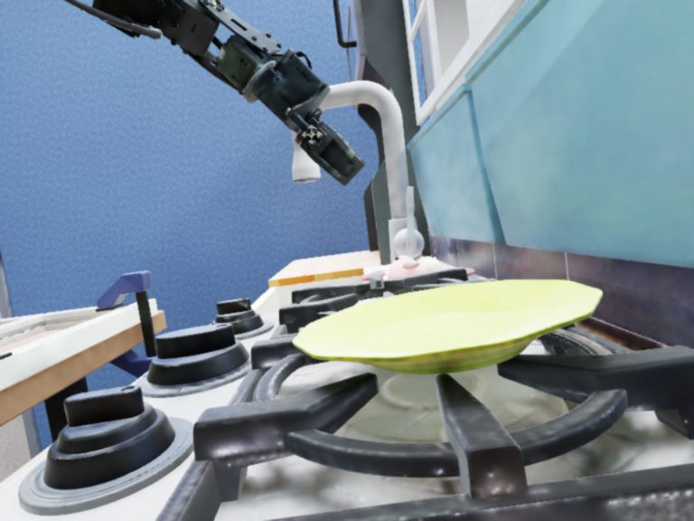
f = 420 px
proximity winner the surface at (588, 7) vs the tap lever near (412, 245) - the surface at (588, 7)
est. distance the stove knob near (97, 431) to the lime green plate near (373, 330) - 9.2 cm
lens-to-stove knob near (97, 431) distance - 12.2 cm
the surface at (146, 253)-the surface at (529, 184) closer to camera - the surface at (529, 184)
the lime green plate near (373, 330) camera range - 15.5 cm
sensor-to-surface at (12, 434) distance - 154.3 cm
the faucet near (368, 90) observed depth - 50.1 cm
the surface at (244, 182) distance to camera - 110.0 cm
